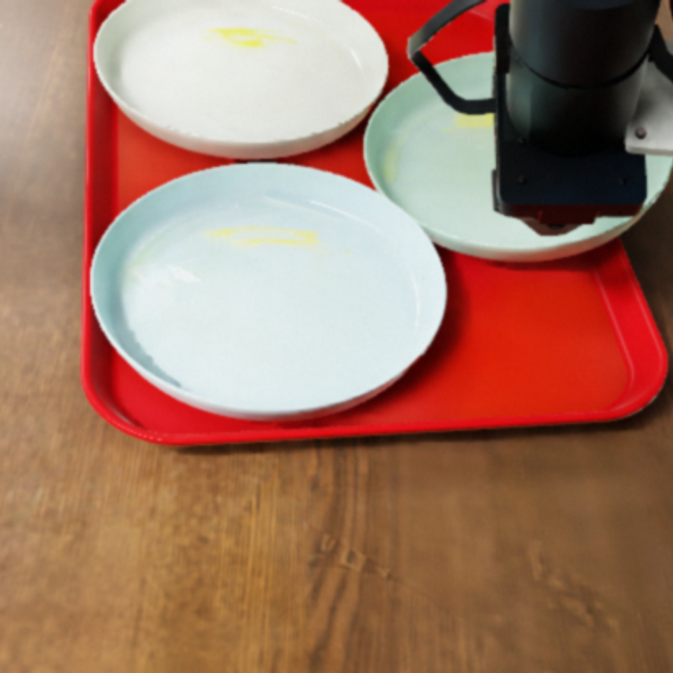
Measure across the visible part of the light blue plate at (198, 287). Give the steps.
Physical size ≈ 18.6 cm
Opposite edges: (90, 293), (447, 293)
Apparent size = 447 - 90 = 357 px
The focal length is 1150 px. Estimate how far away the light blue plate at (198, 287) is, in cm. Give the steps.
Depth = focal length * physical size / apparent size = 1150 * 18.6 / 357 = 59.9 cm
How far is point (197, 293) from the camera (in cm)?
61.5
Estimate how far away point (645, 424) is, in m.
0.600
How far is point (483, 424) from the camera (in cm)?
56.2
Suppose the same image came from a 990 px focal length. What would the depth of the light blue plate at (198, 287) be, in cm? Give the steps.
Depth = focal length * physical size / apparent size = 990 * 18.6 / 357 = 51.6 cm
